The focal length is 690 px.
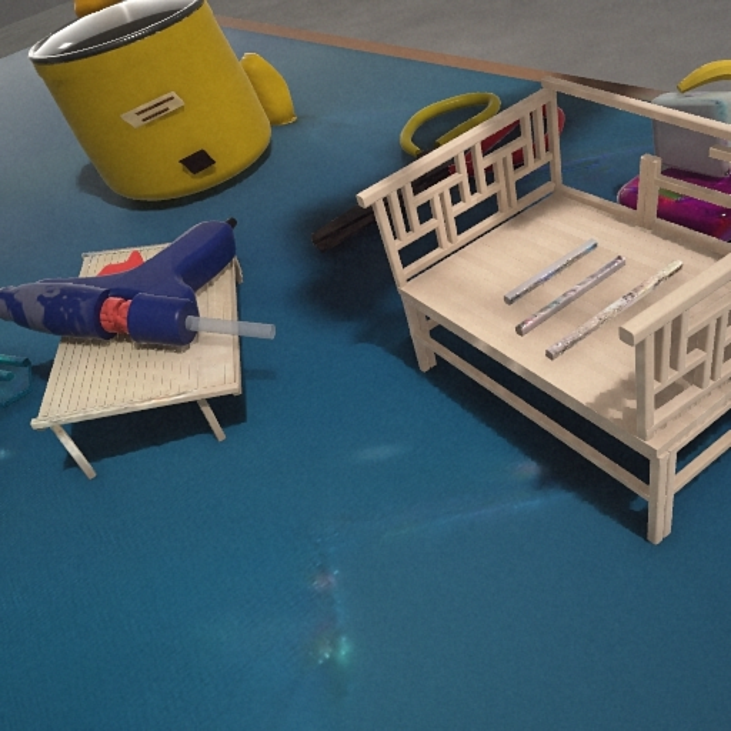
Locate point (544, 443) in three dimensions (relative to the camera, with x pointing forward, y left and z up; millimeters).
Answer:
(286, -74, -32)

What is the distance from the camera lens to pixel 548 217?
0.317 meters

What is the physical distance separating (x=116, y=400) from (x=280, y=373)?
0.085 metres

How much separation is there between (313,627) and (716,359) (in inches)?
6.43

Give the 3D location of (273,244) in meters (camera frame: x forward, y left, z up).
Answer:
(0.469, 0.063, 0.082)

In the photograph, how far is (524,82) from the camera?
0.571 meters

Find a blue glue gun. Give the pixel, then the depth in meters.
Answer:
(157, 297), 0.335 meters

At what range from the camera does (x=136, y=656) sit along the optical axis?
25.8cm

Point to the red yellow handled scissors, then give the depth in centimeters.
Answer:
[409, 133], 52.0 centimeters

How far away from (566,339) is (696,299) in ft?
0.215

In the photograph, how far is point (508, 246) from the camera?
0.308 meters

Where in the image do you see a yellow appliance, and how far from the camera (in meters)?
[134, 134], 0.509 meters

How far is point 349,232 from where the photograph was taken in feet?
1.449

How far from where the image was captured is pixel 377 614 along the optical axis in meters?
0.247

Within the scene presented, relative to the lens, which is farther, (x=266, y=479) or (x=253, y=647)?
(x=266, y=479)

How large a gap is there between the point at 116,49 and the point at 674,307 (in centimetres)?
43.7

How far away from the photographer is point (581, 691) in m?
0.211

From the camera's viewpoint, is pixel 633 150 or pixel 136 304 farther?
pixel 633 150

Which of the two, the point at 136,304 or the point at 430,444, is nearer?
the point at 430,444

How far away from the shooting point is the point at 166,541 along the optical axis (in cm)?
29.6

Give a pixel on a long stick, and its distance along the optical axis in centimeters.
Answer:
(521, 331), 25.8 centimeters
